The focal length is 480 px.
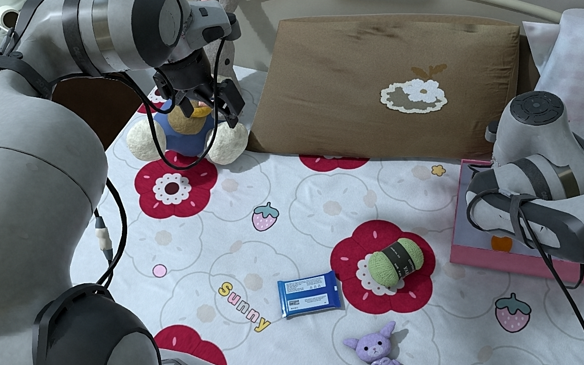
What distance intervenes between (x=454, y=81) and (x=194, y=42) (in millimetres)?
540

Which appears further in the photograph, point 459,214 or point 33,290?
point 459,214

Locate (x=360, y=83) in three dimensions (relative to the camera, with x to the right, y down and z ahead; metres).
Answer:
(0.152, -0.220, 1.061)

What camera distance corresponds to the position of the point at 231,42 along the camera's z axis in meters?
1.20

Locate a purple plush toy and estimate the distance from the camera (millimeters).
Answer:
(365, 347), 945 millimeters

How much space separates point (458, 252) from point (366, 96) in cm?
38.9

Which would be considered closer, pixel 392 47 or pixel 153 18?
pixel 153 18

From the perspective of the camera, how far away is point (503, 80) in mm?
920

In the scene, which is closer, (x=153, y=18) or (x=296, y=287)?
(x=153, y=18)

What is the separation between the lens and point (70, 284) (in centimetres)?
37.3

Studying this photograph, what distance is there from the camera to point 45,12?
1.773 ft

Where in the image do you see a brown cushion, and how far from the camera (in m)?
(349,83), 1.073 m

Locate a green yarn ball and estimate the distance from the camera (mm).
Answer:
(400, 252), 1004 mm

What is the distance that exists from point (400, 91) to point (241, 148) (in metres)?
0.42

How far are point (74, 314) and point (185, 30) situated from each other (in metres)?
0.44

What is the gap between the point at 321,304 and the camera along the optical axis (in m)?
1.02

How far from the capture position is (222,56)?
1173 millimetres

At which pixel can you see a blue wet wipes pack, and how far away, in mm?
(311, 295), 1039 mm

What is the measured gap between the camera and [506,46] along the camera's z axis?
2.891ft

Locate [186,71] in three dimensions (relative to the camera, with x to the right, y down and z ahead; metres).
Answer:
(-0.155, -0.163, 0.701)

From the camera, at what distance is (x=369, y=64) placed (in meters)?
1.03
